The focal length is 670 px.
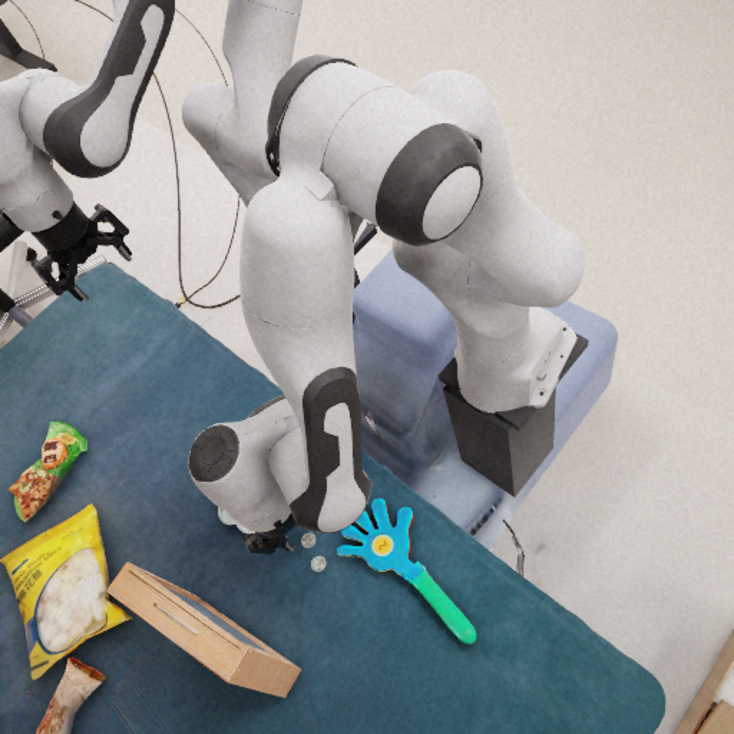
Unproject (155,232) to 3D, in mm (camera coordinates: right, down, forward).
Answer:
(-806, -511, 2560)

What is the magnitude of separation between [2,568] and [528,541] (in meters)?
1.163

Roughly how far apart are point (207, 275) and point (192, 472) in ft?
5.582

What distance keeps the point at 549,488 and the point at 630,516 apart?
20.2cm

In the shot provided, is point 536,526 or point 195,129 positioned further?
point 536,526

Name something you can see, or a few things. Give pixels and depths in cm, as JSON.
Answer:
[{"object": "green snack bag", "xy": [48, 473], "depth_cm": 124.2}, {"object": "yellow snack bag", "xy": [50, 607], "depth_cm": 109.4}, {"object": "light brown box", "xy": [244, 665], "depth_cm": 83.0}]

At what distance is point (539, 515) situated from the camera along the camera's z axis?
1.707m

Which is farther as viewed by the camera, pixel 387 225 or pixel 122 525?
pixel 122 525

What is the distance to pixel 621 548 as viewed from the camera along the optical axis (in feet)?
5.331

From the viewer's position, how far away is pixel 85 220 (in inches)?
38.09

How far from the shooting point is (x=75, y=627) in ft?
3.583

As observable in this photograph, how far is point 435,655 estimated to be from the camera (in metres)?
0.973

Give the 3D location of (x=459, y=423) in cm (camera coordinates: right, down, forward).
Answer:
(17.6, 10.8, 127.8)

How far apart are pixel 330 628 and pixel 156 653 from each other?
28.5 centimetres

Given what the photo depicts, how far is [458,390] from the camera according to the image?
1174 mm

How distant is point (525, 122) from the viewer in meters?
2.422

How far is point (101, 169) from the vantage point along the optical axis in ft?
2.741

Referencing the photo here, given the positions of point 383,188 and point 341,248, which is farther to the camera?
point 341,248
